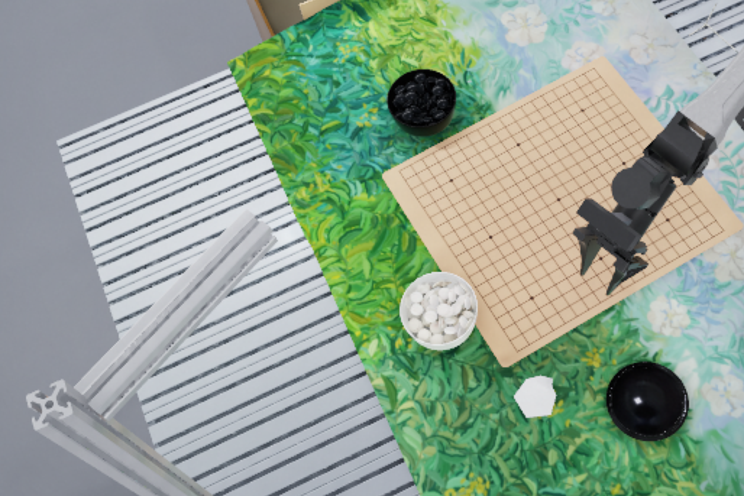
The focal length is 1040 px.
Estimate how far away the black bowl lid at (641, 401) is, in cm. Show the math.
True span ≈ 13.0 cm
Edges: (606, 401), (688, 401)
Apparent span = 688 − 606 = 82 px
Distance from the camera = focal length × true span / apparent span = 1040 × 13.0 / 82 = 164.9 cm
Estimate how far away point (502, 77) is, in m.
2.004
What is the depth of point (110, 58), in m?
3.047
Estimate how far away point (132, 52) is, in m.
3.051
